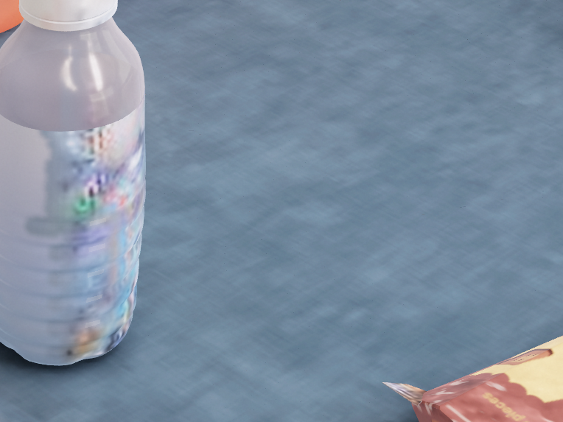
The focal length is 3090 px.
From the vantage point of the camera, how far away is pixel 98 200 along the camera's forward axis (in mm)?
1073

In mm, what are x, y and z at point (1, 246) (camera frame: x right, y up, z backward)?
(-99, -12, -1089)

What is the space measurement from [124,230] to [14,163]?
4.8 centimetres

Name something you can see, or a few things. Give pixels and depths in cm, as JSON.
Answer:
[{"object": "clear plastic bottle", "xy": [49, 311], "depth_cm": 109.4}]

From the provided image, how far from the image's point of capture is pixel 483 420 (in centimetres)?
104.8

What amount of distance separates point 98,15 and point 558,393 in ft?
0.668

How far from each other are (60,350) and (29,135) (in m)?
0.088

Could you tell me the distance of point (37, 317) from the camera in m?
1.097

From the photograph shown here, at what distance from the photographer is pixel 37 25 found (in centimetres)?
105.1

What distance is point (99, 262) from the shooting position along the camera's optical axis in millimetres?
1087

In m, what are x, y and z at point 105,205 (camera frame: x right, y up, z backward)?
(-0.062, 0.002, -1.076)

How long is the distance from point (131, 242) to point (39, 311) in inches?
1.60

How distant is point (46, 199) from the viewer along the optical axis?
1070mm

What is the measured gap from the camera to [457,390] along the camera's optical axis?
3.503 ft

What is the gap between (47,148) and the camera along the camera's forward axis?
3.480ft
